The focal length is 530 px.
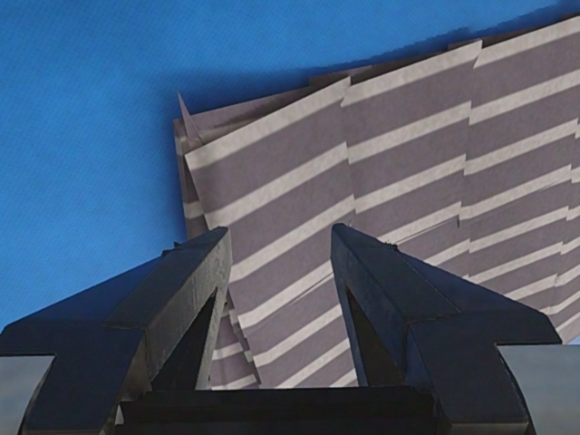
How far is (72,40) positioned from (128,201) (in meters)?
0.061

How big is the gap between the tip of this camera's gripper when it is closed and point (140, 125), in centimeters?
6.7

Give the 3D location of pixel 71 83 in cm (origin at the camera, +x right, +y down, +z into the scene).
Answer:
(-7.0, -4.3, 17.0)

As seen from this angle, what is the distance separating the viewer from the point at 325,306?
25.0 centimetres

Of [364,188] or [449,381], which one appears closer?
[449,381]

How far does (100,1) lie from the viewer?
0.531 feet

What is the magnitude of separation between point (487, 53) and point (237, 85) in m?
0.109

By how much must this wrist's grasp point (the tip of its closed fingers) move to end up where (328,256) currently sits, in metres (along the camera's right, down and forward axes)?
(0.020, 0.012, 0.073)

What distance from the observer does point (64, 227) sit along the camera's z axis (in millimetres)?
194

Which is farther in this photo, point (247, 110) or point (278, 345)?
point (278, 345)

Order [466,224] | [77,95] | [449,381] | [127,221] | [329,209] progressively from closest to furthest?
[449,381] → [77,95] → [127,221] → [329,209] → [466,224]

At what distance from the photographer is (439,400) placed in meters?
0.074

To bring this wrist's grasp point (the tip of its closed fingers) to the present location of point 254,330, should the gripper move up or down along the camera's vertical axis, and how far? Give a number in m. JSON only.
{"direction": "down", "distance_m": 0.043}

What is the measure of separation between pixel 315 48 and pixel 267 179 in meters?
0.053

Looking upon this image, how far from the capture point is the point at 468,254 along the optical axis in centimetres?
28.7

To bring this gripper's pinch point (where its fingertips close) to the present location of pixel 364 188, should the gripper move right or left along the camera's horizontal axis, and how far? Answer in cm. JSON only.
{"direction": "right", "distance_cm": 3.5}

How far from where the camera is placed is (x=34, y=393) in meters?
0.076

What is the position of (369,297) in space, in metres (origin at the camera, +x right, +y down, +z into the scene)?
(0.017, 0.017, 0.112)

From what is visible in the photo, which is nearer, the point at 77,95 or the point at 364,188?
the point at 77,95

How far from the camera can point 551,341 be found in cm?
8.3

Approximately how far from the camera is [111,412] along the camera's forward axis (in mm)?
73

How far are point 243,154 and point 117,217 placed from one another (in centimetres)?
5.5

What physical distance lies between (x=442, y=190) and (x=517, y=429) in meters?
0.190

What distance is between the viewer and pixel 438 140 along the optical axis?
235mm

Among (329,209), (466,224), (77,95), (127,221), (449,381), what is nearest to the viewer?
(449,381)

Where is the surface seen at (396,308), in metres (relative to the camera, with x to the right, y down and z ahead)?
(0.018, 0.016, 0.092)

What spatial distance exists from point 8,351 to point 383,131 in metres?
0.171
